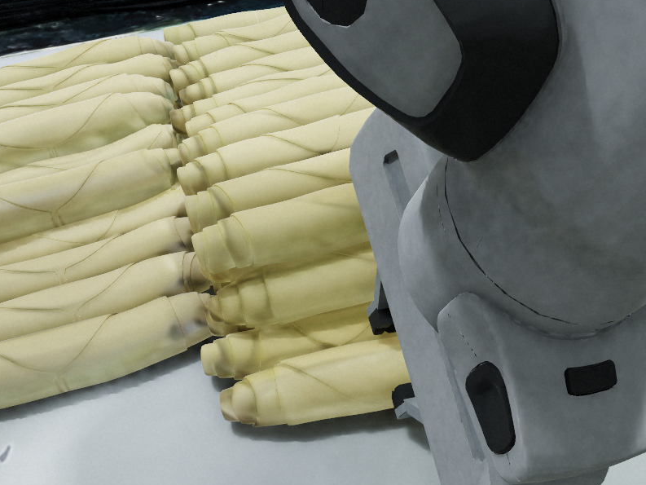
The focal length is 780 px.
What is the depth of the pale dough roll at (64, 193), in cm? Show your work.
Actual size ≈ 3.6 cm
Edges: (59, 172), (72, 223)
Size in the image = √((72 − 59)² + (223 − 172)²) = 53 px
Depth = focal length × actual size / size in the image = 780 × 3.6 / 53 = 53.0 cm
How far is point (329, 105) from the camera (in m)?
0.506
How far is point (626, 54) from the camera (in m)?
0.175
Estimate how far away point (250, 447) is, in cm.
40.8
